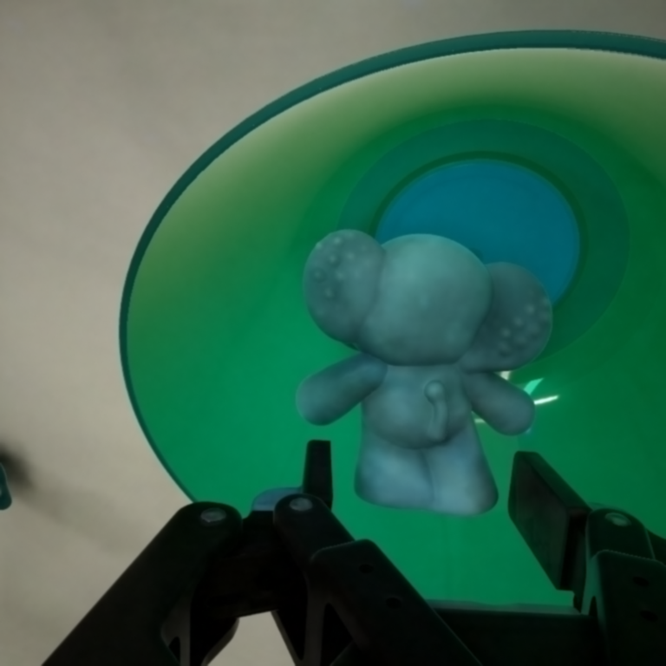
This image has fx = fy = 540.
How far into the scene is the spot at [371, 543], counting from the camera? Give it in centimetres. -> The camera is 9.6 cm from the spot at [371, 543].
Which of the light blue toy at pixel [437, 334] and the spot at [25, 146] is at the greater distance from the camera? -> The spot at [25, 146] is further.
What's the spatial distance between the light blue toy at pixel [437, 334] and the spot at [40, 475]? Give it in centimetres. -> Around 27.9 cm.
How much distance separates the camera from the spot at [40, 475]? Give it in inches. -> I'd say 12.5 in.
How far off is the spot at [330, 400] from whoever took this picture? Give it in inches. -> 6.2 in, roughly.
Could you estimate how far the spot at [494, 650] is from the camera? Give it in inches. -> Its depth is about 3.2 in.
